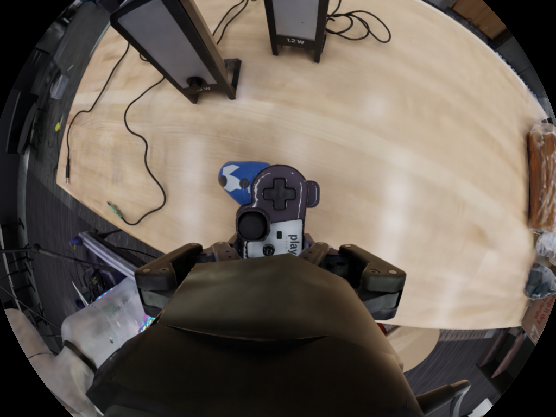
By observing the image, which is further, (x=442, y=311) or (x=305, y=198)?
(x=442, y=311)

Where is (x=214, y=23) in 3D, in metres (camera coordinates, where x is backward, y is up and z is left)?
(-0.216, 0.298, 0.102)

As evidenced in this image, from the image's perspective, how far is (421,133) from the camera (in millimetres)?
203

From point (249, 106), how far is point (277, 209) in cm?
15.0

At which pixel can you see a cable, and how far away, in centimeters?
(352,23), 15.6 centimeters

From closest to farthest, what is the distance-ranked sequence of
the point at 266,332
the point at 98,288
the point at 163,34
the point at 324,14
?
the point at 266,332 < the point at 163,34 < the point at 324,14 < the point at 98,288

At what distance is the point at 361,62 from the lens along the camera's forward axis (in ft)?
0.664

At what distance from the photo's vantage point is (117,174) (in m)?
0.258

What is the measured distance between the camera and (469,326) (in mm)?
215

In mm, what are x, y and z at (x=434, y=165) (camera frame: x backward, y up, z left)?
(-205, 56, -207)

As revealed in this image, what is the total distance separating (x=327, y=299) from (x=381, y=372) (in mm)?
20

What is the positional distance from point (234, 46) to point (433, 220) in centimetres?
36.6

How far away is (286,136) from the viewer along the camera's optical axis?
0.737 feet

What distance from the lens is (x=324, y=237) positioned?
231 millimetres

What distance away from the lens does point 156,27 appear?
0.298 feet

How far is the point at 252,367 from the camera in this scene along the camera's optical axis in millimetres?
18

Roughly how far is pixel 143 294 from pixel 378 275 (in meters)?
0.116

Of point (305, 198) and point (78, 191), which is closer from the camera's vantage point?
point (305, 198)
